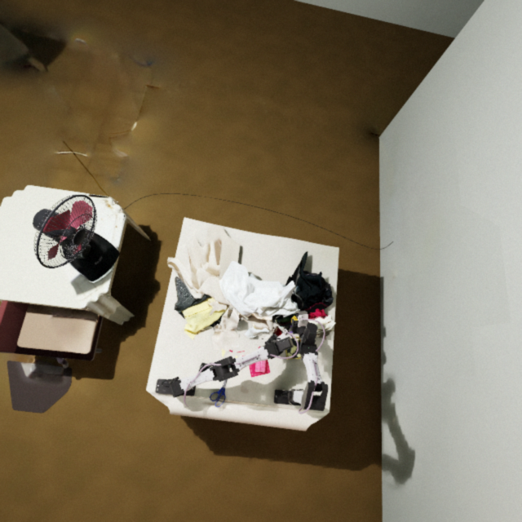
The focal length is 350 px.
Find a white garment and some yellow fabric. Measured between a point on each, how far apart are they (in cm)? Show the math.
White garment: pixel (274, 299), depth ≈ 181.7 cm
Yellow fabric: pixel (200, 316), depth ≈ 186.4 cm
Offset in the image plane ≈ 40.7 cm
Depth offset = 186.4 - 181.7 = 4.7 cm
Total distance = sqrt(offset in the image plane^2 + depth offset^2) = sqrt(40.7^2 + 4.7^2) = 41.0 cm
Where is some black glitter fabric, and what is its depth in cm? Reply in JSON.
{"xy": [182, 303], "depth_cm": 184.6}
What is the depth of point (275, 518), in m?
2.360
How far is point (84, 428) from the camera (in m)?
2.336
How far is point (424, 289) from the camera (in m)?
2.344
